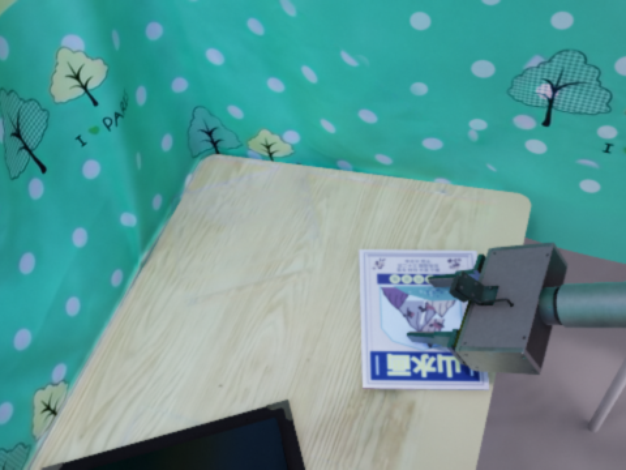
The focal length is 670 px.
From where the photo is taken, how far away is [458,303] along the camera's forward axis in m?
0.90

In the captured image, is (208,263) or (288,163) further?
(288,163)

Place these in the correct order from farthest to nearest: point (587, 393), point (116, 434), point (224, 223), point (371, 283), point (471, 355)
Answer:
point (587, 393)
point (224, 223)
point (371, 283)
point (116, 434)
point (471, 355)

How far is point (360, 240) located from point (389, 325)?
5.76 inches

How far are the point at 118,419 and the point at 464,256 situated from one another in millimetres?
511

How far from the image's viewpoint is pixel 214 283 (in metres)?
0.96

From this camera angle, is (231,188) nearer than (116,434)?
No

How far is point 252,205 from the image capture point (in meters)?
1.04

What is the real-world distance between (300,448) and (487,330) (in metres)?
0.26

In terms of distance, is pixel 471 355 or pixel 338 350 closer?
pixel 471 355

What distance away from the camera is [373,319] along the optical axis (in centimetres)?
89.7

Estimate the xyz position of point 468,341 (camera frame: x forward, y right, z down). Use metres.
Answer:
(0.776, 0.176, 0.120)

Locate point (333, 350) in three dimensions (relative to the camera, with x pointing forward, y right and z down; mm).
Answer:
(881, 26, 150)

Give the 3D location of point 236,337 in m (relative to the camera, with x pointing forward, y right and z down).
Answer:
(0.909, -0.103, 0.139)

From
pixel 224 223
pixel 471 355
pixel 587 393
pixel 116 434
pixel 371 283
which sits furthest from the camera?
pixel 587 393

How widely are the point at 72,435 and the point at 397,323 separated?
0.44 m

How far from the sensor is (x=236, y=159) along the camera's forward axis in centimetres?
110.6

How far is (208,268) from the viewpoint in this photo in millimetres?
982

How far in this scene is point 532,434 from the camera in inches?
60.13

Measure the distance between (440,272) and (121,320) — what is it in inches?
17.72

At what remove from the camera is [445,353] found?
858 millimetres

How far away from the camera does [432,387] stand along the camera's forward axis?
0.83m

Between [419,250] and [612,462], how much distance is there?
84.6cm
